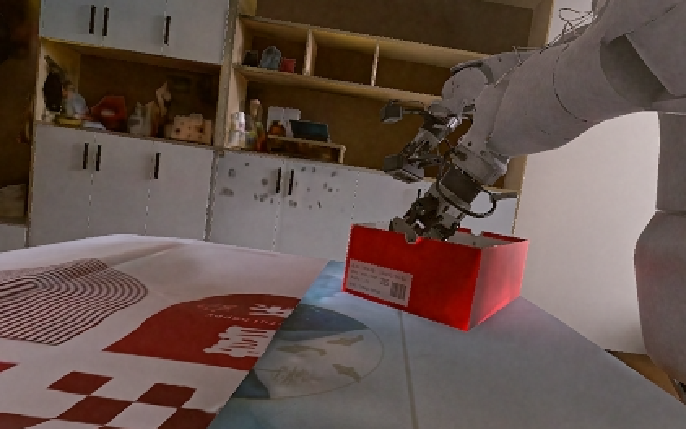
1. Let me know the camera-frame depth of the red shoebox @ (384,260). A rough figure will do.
Somewhere near 23 in.
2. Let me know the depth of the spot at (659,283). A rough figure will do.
Somewhere near 17 in.
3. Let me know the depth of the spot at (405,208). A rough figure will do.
Somewhere near 91 in.
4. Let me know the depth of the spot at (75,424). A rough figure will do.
Somewhere near 10 in.
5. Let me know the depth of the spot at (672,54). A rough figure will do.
Somewhere near 10 in.
